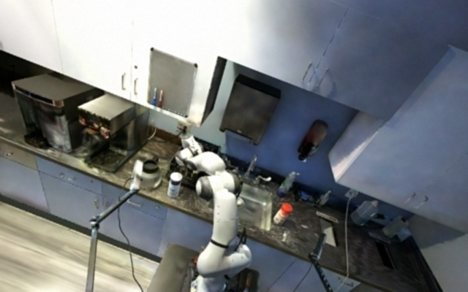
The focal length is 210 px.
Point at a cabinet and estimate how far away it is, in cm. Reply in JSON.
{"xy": [216, 88], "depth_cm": 145.6}
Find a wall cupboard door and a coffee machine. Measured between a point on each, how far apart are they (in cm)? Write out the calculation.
Wall cupboard door: pixel (189, 53), depth ≈ 117.0 cm
Coffee machine: pixel (107, 119), depth ≈ 122.2 cm
Difference across the image ≈ 59.9 cm
Depth difference = 122.2 - 117.0 = 5.2 cm
Total distance = √(difference across the image² + depth difference²) = √(59.9² + 5.2²) = 60.1 cm
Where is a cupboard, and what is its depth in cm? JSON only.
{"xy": [65, 198], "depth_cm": 166.8}
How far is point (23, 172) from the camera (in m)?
1.60
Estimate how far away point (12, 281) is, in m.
1.52
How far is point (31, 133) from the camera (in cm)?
148.9
